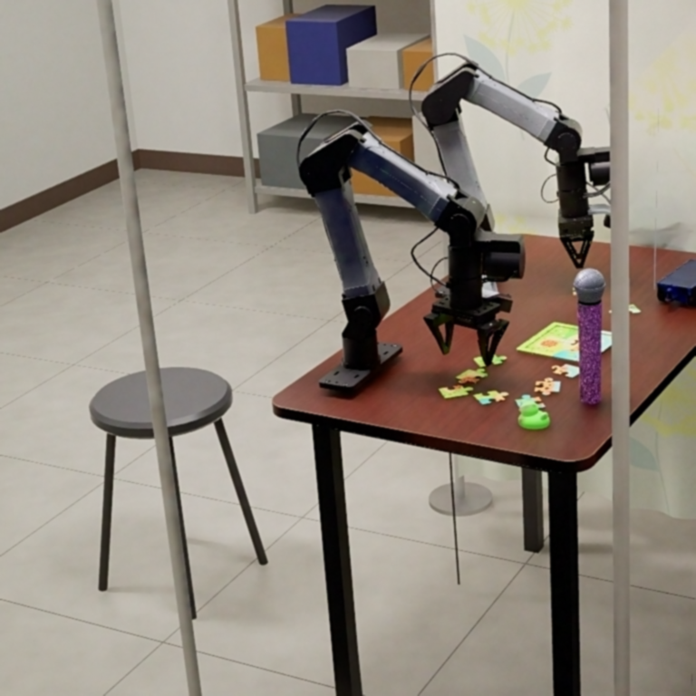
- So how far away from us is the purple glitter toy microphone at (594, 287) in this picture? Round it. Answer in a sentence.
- From the viewpoint of this photo, the purple glitter toy microphone at (594, 287) is 8 ft away.
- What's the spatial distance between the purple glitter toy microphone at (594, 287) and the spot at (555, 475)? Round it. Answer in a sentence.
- The straight-line distance between the purple glitter toy microphone at (594, 287) and the spot at (555, 475) is 1 ft.
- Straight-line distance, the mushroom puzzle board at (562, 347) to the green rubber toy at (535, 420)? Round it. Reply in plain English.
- Straight-line distance, the mushroom puzzle board at (562, 347) to the green rubber toy at (535, 420): 1 ft.
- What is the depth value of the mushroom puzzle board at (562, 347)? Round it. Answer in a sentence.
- Along the camera's viewing axis, the mushroom puzzle board at (562, 347) is 9 ft out.
